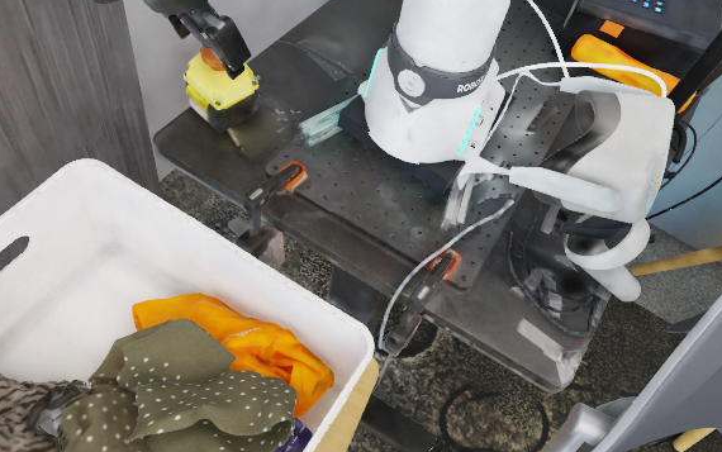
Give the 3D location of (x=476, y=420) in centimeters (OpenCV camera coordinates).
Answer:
(27.8, 46.7, 141.6)

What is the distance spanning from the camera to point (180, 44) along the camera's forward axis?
4.565 feet

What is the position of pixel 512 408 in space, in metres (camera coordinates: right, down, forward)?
(0.371, 0.447, 1.447)

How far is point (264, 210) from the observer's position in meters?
0.757

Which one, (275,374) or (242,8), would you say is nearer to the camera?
(275,374)

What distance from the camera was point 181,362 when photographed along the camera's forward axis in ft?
2.027

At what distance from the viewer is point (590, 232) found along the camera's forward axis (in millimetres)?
665

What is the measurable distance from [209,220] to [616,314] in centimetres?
114.5

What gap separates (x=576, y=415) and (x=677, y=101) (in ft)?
1.754

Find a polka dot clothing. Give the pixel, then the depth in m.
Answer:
(228, 419), 0.560 m

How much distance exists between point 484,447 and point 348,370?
2.836ft

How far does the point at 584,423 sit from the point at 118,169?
3.119ft

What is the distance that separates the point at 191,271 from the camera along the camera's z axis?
71.1 cm

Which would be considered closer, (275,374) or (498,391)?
(275,374)

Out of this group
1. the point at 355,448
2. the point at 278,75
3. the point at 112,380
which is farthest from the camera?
the point at 355,448

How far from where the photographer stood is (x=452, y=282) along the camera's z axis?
0.727m

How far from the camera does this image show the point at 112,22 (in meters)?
0.895

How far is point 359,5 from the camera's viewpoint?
1.012m
